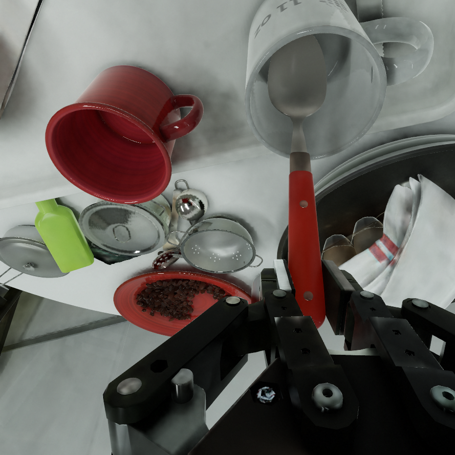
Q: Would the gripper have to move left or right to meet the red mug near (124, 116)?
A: left
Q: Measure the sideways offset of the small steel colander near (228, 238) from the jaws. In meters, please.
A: left 0.054 m
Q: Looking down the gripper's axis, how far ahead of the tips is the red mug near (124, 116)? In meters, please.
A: 0.067 m
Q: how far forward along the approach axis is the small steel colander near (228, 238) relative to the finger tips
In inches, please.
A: 10.1 in
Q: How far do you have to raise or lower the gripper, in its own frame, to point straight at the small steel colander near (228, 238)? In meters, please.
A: down 0.060 m
